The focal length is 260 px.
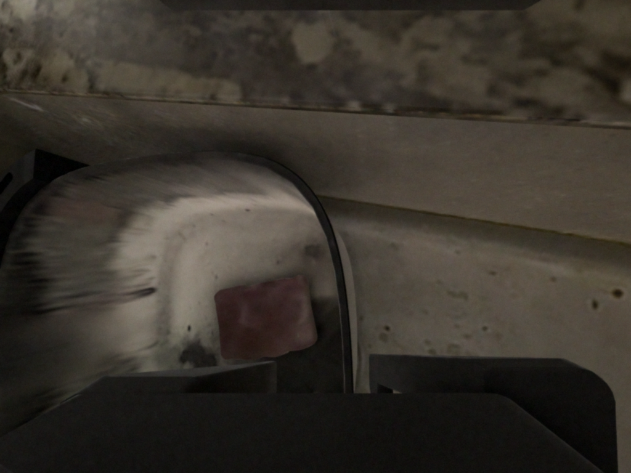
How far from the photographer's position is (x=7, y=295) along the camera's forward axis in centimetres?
17.3

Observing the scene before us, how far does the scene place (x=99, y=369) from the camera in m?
0.22

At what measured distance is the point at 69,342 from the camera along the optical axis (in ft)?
0.67

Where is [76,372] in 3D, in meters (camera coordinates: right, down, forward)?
(-0.187, 0.107, 0.207)

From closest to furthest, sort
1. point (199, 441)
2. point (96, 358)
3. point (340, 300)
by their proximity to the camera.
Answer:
1. point (199, 441)
2. point (340, 300)
3. point (96, 358)

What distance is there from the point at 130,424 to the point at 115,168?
169 millimetres

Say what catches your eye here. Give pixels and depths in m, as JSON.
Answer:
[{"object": "purple sponge", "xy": [260, 326], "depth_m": 0.240}]

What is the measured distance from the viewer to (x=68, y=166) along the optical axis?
0.18 metres

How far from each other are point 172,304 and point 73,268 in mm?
98

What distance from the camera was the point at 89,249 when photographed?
0.21 m

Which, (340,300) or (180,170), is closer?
(340,300)

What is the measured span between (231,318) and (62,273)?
0.432 ft

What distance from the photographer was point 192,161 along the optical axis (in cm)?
14.8

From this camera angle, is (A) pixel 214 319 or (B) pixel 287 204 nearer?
(B) pixel 287 204

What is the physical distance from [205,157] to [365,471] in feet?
0.48

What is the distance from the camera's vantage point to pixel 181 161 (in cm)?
14.8

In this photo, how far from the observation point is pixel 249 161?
0.444 ft

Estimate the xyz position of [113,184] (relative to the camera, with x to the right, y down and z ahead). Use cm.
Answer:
(-13.8, -3.6, 18.0)
